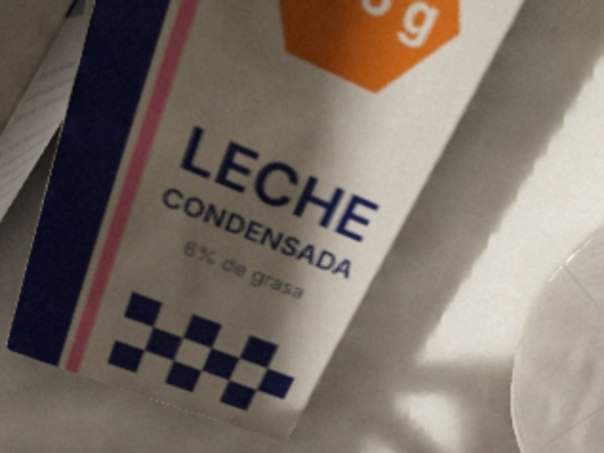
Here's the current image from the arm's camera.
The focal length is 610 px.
Does the camera see the spot at pixel (492, 425) from a shorter distance than the spot at pixel (166, 59)?
no
Does the camera see the spot at pixel (469, 275) from a shorter distance than the spot at pixel (14, 46)?
no
Let me know the depth of the white blue carton at (214, 250). No need to be exact.
approx. 4 inches
Does the gap between the lens and the spot at pixel (393, 113) exceed 6.9 inches?
no
How far away does the spot at pixel (113, 326) sit from the point where this was shot? No need to be exact.
approx. 5 inches
Does the spot at pixel (353, 244) sit beyond the 10 inches mark from the camera?
no
Give an estimate of the distance between the spot at pixel (353, 244) and the white blue carton at (214, 250). No need to be exact.
approx. 1 inch
